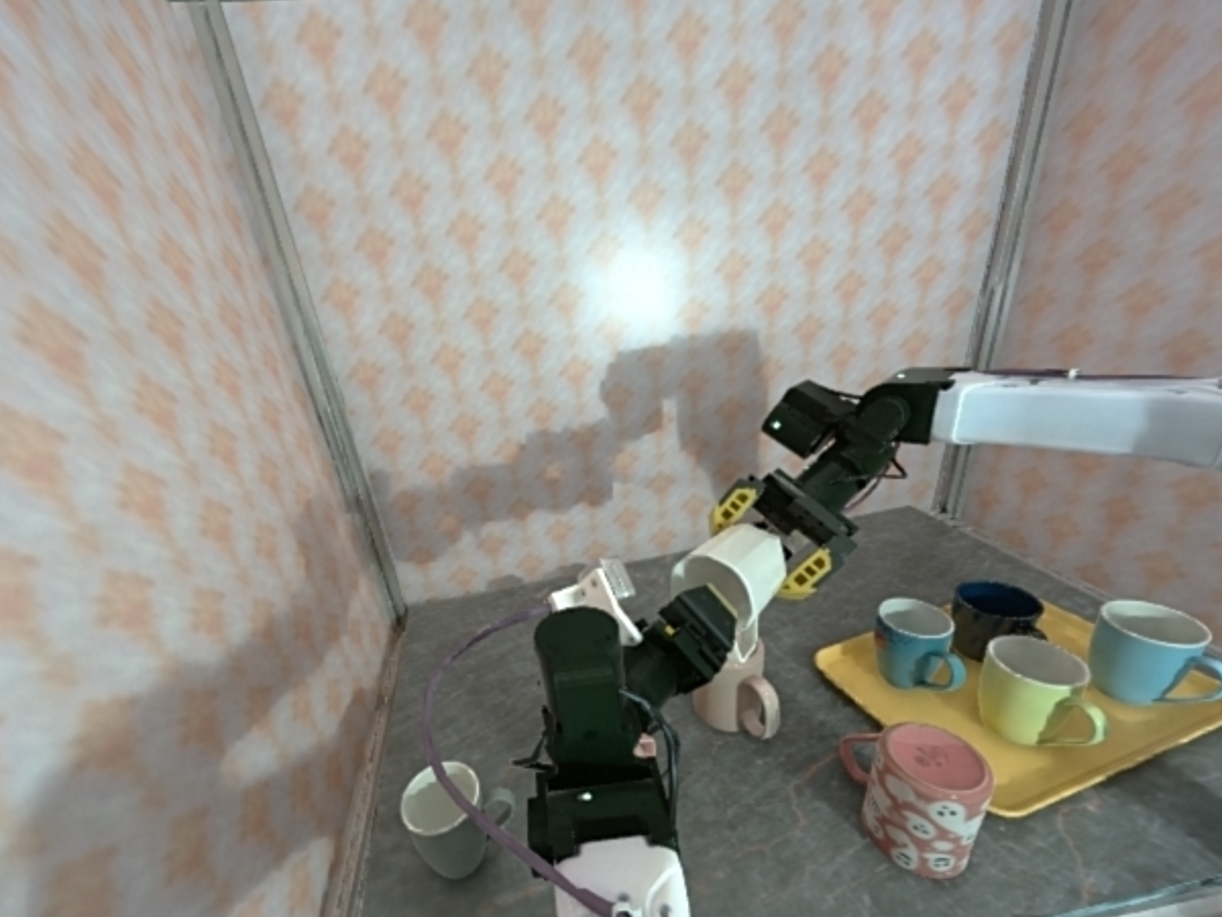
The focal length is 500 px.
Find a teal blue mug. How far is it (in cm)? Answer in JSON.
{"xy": [905, 651], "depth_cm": 63.0}
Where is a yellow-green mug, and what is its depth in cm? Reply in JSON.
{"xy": [1056, 679], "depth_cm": 57.5}
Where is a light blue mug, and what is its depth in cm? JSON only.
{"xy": [1159, 651], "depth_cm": 55.4}
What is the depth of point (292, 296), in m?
0.781
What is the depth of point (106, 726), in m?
0.342
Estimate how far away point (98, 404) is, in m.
0.389
